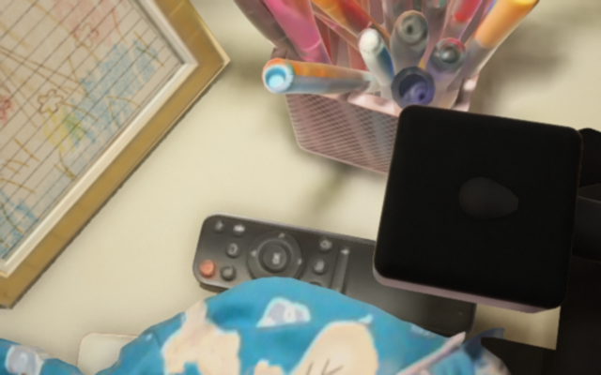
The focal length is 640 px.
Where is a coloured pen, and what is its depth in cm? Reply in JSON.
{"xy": [324, 81], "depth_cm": 21.2}
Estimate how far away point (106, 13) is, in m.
0.289
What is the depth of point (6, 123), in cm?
28.2
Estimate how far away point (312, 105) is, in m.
0.272
